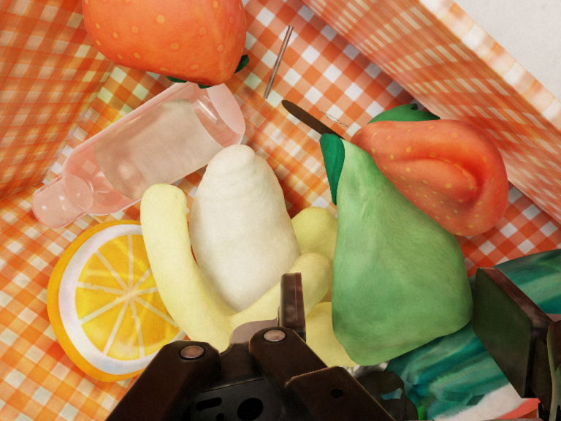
1. Is it the small pink bottle located at x=177, y=138 or the red plush strawberry located at x=472, y=180 that's closer to the camera?
The red plush strawberry
2. Please determine how far apart the spot at pixel x=368, y=58 and the green toy located at x=407, y=265 are.
8 centimeters
3. depth of the green toy located at x=407, y=265
16 centimeters
4. delta depth the spot at pixel x=543, y=186 vs the spot at pixel x=418, y=1?
7 centimeters
5. Determine whether the spot at pixel x=380, y=353 is located at a distance greater than 30 centimeters from the camera.
No
